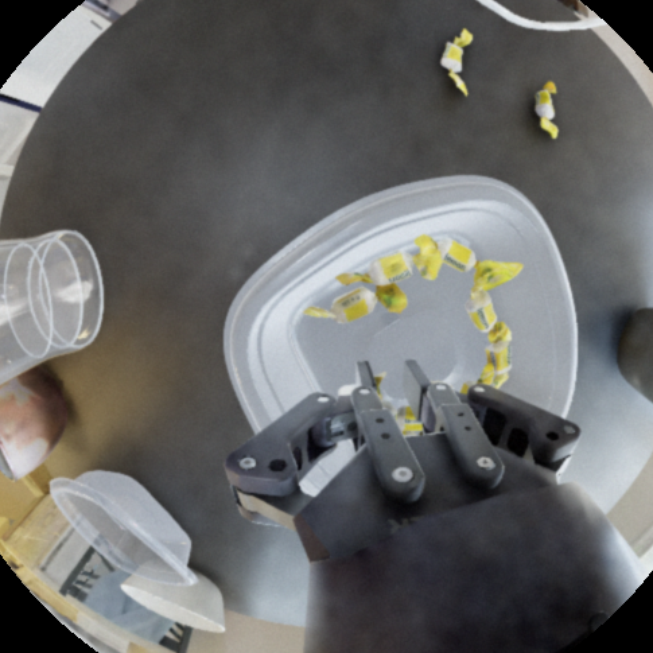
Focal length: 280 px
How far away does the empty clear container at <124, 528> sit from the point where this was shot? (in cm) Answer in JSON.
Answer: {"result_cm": 24.1}
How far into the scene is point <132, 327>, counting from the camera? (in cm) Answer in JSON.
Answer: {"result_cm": 16.7}
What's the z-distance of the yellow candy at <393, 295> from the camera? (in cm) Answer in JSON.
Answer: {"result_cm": 14.4}
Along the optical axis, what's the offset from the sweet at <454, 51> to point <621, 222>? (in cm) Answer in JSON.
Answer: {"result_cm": 2.8}
